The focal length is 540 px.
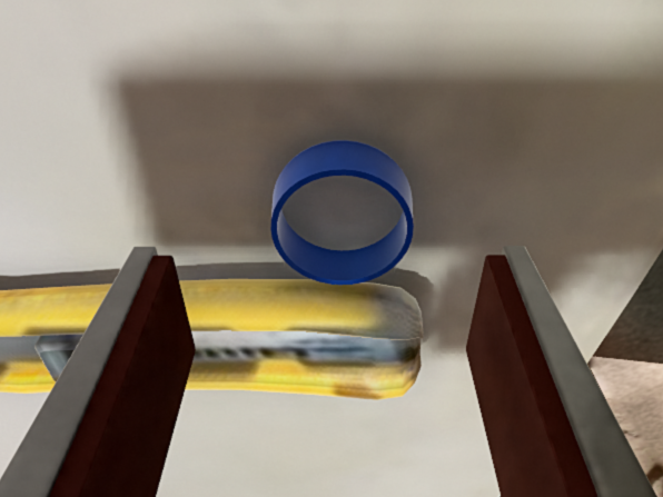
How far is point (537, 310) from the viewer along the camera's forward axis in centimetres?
7.6

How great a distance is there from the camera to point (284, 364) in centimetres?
15.0

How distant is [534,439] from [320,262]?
76mm

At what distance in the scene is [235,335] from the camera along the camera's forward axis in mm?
143

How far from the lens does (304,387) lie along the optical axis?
146 millimetres

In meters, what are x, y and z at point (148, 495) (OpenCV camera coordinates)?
(-0.026, 0.035, 0.077)

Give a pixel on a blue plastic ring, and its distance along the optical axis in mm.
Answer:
(327, 259), 136 mm

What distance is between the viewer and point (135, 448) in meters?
0.07

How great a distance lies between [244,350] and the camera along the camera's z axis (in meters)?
0.15

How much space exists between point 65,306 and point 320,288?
6.4cm

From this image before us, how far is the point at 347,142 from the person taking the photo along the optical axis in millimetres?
119

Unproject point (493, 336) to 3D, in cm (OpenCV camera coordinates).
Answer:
(2.5, 1.4, 8.3)

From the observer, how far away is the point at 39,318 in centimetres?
13.6

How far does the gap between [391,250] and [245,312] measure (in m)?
0.04

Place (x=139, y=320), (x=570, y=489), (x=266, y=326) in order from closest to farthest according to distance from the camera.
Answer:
(x=570, y=489), (x=139, y=320), (x=266, y=326)

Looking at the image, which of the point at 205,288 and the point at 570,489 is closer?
the point at 570,489

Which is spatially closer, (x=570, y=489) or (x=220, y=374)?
(x=570, y=489)
